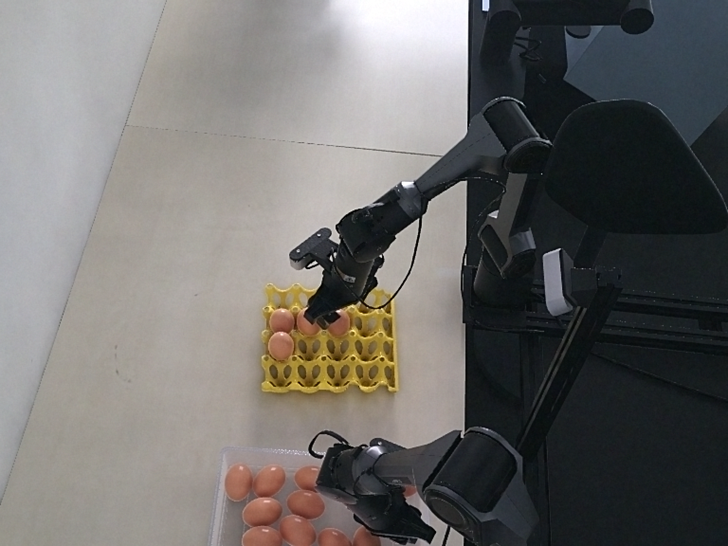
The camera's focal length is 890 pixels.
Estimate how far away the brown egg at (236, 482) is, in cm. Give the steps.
Real size ≈ 4.9 cm
Edges: (226, 493), (250, 470)
Size in the image = √((250 - 226)² + (493 - 470)²) = 33 px
Depth = focal length · real size / size in the image = 890 · 4.9 / 33 = 132.2 cm
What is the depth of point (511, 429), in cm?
229.3
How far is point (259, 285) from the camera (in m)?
1.594
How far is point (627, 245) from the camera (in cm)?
268.4
